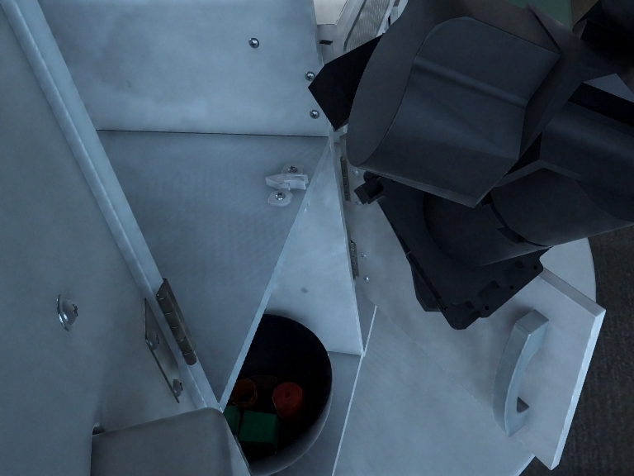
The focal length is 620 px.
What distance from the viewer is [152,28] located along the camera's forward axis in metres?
0.45

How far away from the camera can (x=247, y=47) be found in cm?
44.1

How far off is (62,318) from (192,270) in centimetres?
24.0

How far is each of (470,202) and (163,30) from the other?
1.000 feet

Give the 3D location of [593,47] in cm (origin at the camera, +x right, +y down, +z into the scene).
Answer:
(10.5, -7.2, 23.5)

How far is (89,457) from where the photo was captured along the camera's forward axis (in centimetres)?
14.7

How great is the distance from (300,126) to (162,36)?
0.393 ft

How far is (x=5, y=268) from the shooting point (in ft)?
0.42

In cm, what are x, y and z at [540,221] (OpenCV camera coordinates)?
(9.0, -0.7, 24.8)

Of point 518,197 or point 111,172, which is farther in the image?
point 518,197

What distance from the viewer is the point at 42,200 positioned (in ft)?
0.52

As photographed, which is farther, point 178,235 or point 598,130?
point 178,235

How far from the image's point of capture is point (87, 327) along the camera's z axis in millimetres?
169

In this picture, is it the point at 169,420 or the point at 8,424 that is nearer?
the point at 8,424

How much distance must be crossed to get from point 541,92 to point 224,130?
331 mm

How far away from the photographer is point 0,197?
0.13 m

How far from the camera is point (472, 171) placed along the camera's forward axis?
21.9 centimetres

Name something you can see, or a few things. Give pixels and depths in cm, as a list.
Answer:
- green block (250, 436): 58.7 cm
- red cylinder (289, 400): 60.1 cm
